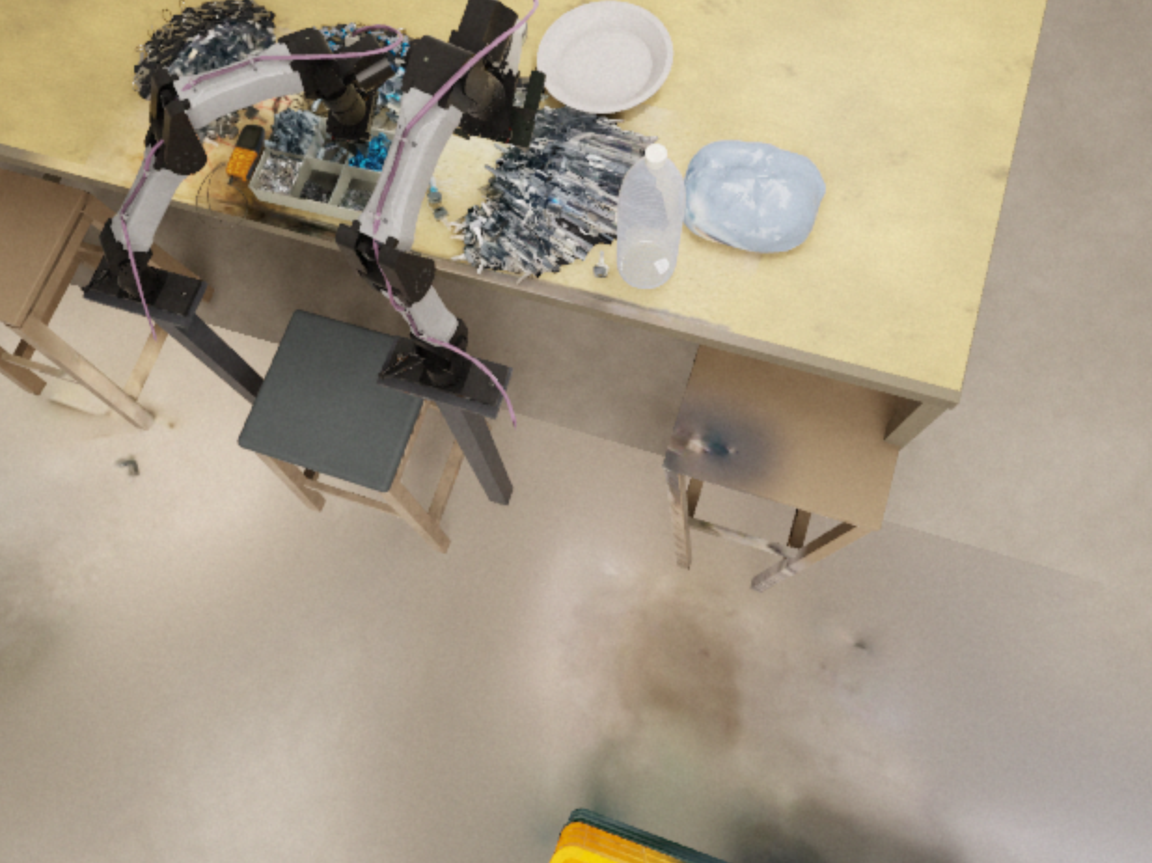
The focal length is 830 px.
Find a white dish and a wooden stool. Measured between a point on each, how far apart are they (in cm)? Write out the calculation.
White dish: pixel (597, 69), depth: about 162.2 cm
Wooden stool: pixel (755, 438), depth: about 165.9 cm
Offset across the image: about 78.5 cm
Depth offset = 165.9 - 162.2 = 3.7 cm
Total distance = sqrt(offset across the image^2 + depth offset^2) = sqrt(78.5^2 + 3.7^2) = 78.6 cm
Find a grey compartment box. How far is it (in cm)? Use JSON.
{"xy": [312, 172], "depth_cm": 162.2}
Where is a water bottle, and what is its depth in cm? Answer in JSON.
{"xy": [649, 204], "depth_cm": 124.5}
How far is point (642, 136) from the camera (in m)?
1.565
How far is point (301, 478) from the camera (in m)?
2.102
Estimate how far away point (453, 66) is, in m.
0.963
